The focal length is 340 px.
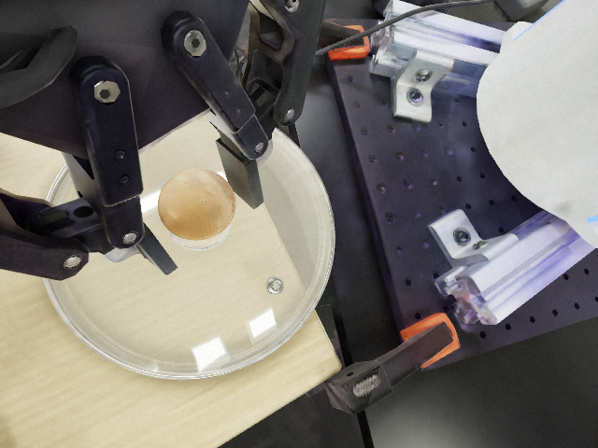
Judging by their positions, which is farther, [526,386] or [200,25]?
[526,386]

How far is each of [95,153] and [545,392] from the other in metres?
0.355

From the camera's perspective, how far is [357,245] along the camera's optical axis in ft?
0.897

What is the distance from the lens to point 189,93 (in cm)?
10.5

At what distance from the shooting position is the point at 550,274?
24.9cm

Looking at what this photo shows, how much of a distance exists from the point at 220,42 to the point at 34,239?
0.077 meters

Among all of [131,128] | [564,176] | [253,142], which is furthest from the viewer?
[564,176]

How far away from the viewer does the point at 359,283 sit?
0.873 ft

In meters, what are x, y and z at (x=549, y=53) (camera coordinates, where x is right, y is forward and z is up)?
(0.155, 0.212, 0.105)

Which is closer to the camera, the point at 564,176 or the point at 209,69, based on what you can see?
the point at 209,69

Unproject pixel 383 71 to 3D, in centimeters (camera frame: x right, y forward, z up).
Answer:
(7.3, 29.9, 13.3)

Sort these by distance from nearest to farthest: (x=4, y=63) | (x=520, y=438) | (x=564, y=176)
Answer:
(x=4, y=63) → (x=564, y=176) → (x=520, y=438)

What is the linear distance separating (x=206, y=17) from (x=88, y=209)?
0.074 meters

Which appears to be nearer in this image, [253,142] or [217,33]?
[217,33]

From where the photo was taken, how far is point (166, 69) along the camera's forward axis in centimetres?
9.4

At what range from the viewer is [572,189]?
8.84 inches

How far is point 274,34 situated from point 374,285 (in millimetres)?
194

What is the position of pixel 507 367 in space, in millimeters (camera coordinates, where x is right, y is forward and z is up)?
(169, 279, -116)

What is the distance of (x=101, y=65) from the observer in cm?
7.7

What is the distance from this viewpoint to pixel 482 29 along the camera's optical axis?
0.974 ft

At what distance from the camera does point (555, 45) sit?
8.32 inches

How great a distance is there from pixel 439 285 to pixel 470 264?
0.090 ft

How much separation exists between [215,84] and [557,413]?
0.353 m
